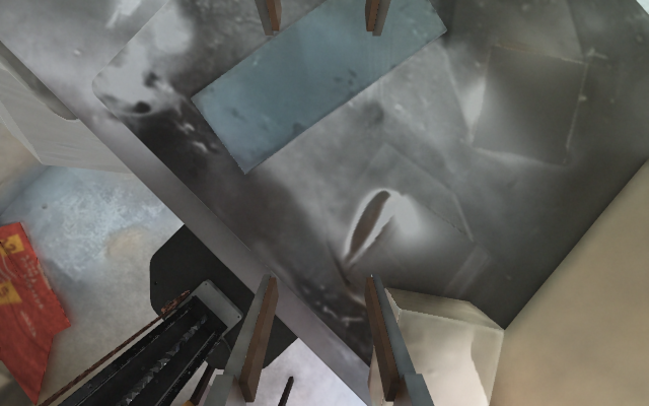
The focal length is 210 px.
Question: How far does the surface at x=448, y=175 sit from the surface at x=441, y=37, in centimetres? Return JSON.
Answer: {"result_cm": 11.0}

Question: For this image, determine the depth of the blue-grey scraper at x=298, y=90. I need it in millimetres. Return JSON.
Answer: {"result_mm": 164}

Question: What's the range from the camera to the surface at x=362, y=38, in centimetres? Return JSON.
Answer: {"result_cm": 16.2}

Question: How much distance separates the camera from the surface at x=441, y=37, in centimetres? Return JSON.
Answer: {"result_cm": 16.5}

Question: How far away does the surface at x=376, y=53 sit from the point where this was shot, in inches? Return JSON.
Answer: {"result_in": 6.4}

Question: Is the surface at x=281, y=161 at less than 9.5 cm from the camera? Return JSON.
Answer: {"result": false}

